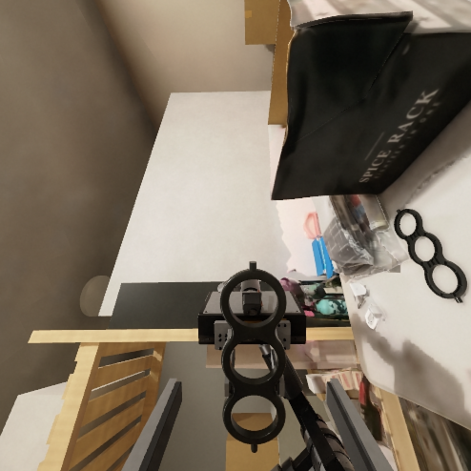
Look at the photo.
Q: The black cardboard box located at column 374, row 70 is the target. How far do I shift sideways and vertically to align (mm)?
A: Right by 148 mm, up by 270 mm.
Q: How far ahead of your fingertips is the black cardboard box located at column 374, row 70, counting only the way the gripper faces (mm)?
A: Around 145 mm.
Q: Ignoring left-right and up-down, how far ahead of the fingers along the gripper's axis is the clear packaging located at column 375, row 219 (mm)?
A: Around 327 mm.
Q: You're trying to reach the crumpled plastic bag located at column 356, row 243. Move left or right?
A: Right.
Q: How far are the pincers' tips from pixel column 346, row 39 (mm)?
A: Around 315 mm.
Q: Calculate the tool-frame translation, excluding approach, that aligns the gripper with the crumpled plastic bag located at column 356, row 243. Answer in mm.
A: Right by 244 mm, up by 30 mm.
